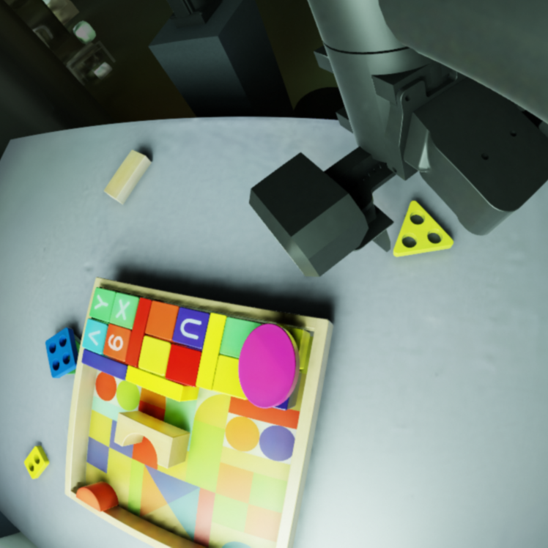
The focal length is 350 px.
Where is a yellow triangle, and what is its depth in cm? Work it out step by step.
Pixel: (419, 247)
Edge pixels: (401, 227), (452, 245)
Size in the image = √((452 - 401)² + (245 - 227)²) = 54 px
True size ≈ 4.5 cm
Distance from the camera = focal length · true size / size in the image = 350 · 4.5 / 54 = 29.2 cm
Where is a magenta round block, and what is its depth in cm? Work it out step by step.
Pixel: (266, 343)
Edge pixels: (268, 323), (268, 408)
Size in the image = 408 - 323 = 85 px
True size ≈ 5.8 cm
Distance from the camera = focal length · true size / size in the image = 350 · 5.8 / 85 = 23.9 cm
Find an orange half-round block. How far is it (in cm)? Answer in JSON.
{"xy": [97, 500], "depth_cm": 22.9}
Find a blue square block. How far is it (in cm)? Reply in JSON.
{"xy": [64, 365], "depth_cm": 29.2}
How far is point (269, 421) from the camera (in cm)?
26.1
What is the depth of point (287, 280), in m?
0.299
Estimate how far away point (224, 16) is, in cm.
44.2
